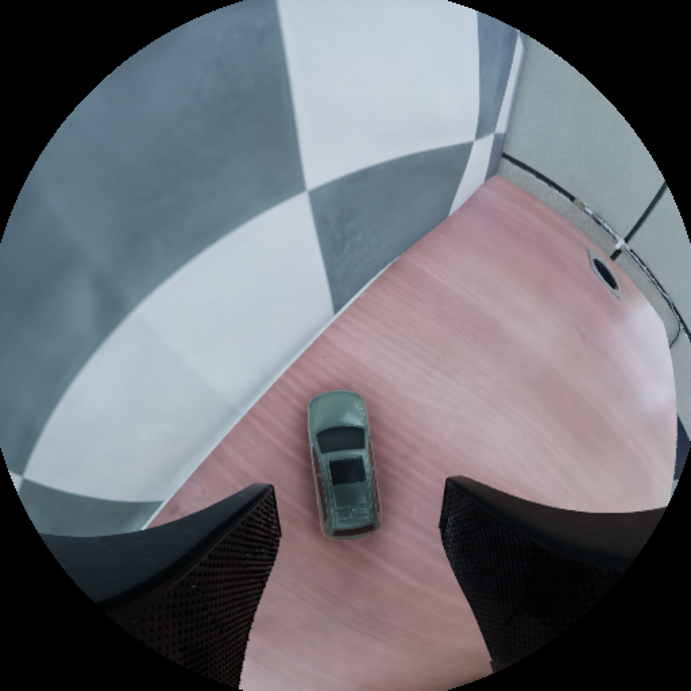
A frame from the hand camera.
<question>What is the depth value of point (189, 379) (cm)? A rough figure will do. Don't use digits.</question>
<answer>eight centimetres</answer>
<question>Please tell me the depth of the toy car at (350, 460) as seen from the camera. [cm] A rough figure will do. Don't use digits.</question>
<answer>nine centimetres</answer>
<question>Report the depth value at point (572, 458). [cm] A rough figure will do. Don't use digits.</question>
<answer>ten centimetres</answer>
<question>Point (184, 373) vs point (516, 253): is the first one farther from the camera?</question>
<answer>nope</answer>
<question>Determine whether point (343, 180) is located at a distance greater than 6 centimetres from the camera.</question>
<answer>yep</answer>
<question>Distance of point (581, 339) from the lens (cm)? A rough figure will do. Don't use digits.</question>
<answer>fourteen centimetres</answer>
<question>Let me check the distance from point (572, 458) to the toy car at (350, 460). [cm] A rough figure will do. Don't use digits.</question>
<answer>fifteen centimetres</answer>
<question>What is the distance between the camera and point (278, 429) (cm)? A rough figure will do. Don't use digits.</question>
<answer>eleven centimetres</answer>
